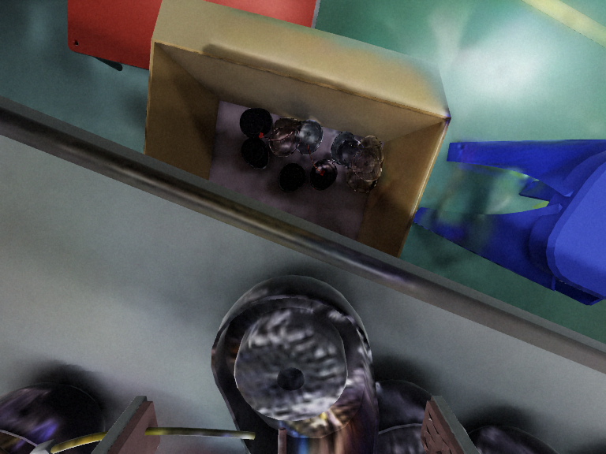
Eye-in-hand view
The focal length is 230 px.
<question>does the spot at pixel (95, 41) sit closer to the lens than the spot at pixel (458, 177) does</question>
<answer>Yes.</answer>
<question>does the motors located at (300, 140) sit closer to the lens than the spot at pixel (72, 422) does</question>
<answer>No.</answer>
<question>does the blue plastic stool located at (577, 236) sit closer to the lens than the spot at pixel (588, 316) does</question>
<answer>Yes.</answer>
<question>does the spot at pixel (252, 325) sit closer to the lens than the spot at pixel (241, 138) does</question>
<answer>Yes.</answer>
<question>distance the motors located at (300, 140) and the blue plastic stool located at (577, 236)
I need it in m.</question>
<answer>0.602 m.</answer>
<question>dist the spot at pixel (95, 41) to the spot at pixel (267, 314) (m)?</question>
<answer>0.821 m.</answer>
